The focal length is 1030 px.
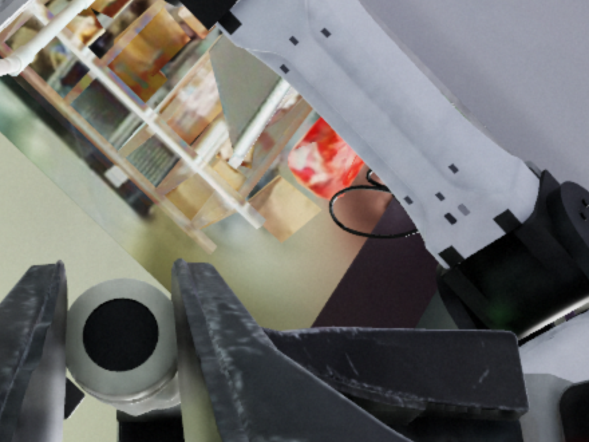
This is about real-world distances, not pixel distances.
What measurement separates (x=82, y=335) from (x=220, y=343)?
0.040m

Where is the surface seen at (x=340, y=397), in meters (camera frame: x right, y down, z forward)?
(0.004, 0.016, 0.096)

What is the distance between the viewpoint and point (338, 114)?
1.920ft

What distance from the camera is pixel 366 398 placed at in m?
0.239

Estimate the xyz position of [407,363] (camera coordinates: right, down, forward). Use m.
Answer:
(0.026, 0.033, 0.252)

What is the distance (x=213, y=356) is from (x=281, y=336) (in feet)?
0.363

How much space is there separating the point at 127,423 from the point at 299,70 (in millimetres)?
348

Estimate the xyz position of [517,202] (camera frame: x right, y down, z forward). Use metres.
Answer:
(0.119, -0.010, 0.582)

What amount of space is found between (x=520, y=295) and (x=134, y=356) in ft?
1.579

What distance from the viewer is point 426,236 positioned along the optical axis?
606mm

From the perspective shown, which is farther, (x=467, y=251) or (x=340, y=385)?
(x=467, y=251)

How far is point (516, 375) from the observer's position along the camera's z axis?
26.6cm

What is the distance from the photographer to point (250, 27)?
0.572 m

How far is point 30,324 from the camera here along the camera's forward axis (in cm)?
11.6

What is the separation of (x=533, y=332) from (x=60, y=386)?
540 mm

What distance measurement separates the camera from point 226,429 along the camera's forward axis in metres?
0.090

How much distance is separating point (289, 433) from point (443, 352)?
0.177 m

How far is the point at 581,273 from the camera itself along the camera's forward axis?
1.914 ft

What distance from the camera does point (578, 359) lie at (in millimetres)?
536
